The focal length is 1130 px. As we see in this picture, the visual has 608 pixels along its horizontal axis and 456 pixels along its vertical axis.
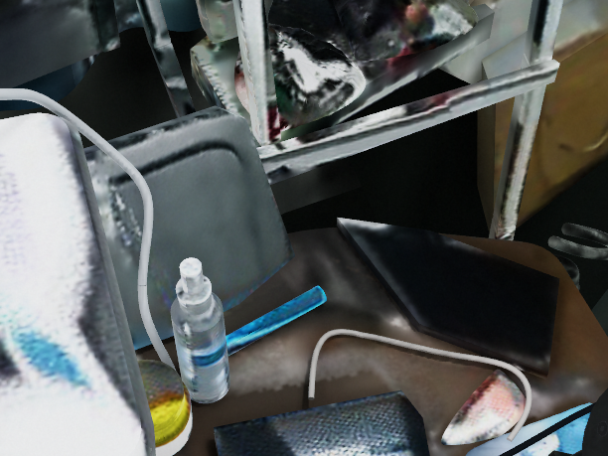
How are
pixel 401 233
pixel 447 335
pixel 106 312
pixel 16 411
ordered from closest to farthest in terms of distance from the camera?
pixel 16 411, pixel 106 312, pixel 447 335, pixel 401 233

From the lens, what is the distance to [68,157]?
0.558 m

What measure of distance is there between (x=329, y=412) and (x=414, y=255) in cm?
13.6

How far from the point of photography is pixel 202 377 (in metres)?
0.678

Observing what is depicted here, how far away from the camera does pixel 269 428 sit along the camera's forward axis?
0.678 m

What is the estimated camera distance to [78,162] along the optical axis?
55.8 centimetres

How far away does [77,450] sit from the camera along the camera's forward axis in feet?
1.503

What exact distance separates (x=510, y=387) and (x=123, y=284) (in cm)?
24.9

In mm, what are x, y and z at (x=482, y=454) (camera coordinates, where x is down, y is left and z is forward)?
(135, -106, 679)

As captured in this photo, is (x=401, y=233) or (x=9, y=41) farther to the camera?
(x=9, y=41)

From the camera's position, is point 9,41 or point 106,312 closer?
point 106,312

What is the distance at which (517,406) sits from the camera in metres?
0.700

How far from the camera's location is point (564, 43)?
0.974 meters

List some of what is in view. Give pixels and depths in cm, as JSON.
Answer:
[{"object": "dark grey slab", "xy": [432, 289], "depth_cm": 74.8}, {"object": "black power bank", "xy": [338, 440], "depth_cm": 67.2}]

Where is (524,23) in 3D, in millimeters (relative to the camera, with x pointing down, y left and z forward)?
(-182, -195, 1002)

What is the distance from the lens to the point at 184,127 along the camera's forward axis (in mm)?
715

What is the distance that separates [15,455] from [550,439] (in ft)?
1.144

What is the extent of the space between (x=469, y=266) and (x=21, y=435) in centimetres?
37.8
